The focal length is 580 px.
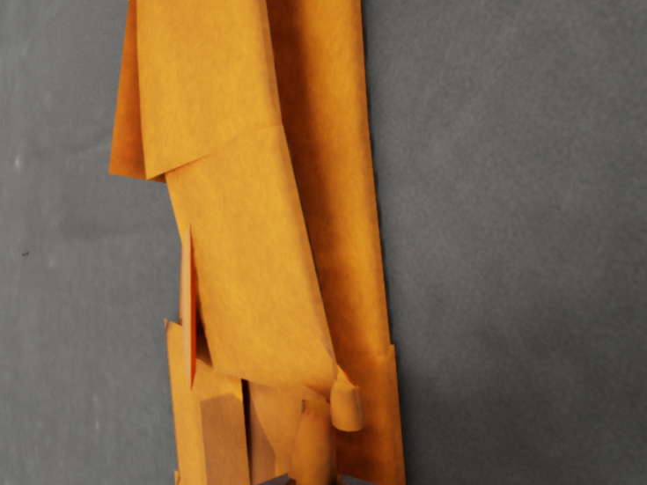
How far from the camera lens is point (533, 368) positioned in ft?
0.565

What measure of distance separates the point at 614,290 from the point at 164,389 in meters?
0.246

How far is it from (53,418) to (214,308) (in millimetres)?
295

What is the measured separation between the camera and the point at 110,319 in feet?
1.204

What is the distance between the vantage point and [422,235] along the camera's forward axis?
197 millimetres

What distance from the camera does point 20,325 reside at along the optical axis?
1.583ft

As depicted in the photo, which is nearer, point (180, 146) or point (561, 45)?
point (561, 45)

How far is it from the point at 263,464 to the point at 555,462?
0.106 metres

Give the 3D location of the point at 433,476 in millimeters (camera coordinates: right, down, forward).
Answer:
(37, 79, 200)

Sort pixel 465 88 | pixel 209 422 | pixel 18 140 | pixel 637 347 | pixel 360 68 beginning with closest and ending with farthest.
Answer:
pixel 637 347 → pixel 465 88 → pixel 360 68 → pixel 209 422 → pixel 18 140

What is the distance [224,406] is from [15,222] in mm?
334

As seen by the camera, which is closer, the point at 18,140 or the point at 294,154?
the point at 294,154

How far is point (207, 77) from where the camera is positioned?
188 mm

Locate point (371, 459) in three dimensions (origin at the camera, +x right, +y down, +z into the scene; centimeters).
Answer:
(1.7, 7.7, 21.0)

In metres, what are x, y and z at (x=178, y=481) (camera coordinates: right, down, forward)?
(-0.073, 0.120, 0.299)

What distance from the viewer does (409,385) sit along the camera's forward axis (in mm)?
205

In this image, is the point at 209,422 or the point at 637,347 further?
the point at 209,422

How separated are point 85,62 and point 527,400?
1.120ft

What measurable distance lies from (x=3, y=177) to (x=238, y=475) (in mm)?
388

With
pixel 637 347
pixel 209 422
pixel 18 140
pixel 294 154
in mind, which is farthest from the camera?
pixel 18 140

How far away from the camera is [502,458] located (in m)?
0.181

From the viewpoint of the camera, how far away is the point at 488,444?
18.4cm

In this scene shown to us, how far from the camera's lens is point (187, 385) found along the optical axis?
10.86 inches
